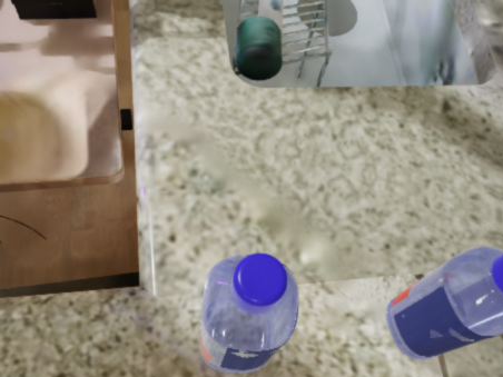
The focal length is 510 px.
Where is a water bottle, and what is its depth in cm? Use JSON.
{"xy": [473, 310], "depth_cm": 34.0}
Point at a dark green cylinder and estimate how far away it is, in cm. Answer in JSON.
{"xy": [260, 48], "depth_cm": 54.5}
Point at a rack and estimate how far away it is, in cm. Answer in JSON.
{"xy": [325, 2], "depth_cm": 66.3}
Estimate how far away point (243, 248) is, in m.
0.476
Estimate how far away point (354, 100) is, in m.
0.566
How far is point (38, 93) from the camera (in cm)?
55.5
